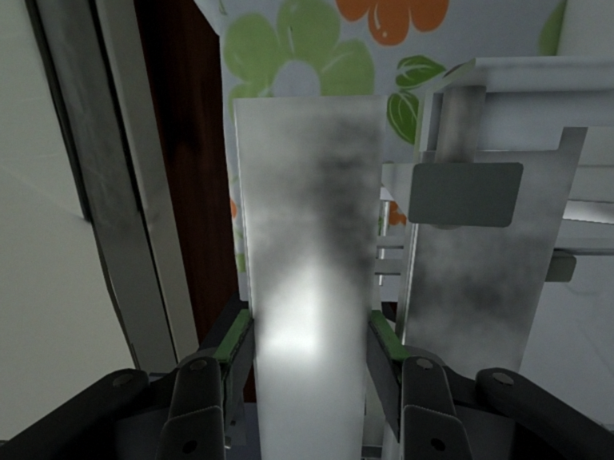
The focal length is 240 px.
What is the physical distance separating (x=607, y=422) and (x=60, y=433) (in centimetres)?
60.9

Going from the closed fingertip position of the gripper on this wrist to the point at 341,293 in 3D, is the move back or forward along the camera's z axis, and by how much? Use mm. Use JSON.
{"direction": "back", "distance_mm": 19}

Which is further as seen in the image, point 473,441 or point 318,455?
point 318,455

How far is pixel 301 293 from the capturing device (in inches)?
4.03

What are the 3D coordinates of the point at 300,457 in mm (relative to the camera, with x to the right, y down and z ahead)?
(-4, 124, 129)

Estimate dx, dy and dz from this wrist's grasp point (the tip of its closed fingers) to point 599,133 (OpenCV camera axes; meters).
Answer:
(0.418, -0.188, 0.220)

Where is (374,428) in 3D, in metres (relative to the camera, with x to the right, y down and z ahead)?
(0.041, 0.121, 0.145)

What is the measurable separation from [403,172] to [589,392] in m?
0.57

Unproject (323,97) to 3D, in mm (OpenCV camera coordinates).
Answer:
(6, -46, 82)

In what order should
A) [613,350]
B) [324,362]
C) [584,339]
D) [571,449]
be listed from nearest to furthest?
[571,449], [324,362], [613,350], [584,339]

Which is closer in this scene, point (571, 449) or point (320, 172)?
point (571, 449)

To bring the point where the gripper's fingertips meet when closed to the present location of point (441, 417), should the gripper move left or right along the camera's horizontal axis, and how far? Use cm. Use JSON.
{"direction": "right", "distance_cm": 2.7}

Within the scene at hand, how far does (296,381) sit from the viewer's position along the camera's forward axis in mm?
115

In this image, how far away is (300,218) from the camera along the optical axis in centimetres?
9.4

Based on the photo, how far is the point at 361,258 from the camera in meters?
0.10

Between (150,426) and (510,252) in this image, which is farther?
(510,252)

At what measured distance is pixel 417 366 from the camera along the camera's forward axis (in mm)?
71

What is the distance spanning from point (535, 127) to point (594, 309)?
499 mm

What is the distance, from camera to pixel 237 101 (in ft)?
0.28

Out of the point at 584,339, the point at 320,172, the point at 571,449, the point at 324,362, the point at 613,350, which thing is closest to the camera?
the point at 571,449

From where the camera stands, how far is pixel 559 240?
110 millimetres

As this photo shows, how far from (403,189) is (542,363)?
61.0 cm

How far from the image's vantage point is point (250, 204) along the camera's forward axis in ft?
0.31

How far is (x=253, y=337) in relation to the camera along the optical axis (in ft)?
0.35

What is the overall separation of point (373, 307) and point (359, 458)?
0.21 meters

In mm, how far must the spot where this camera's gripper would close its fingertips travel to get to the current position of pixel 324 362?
17

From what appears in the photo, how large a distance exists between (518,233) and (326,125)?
8.3 centimetres
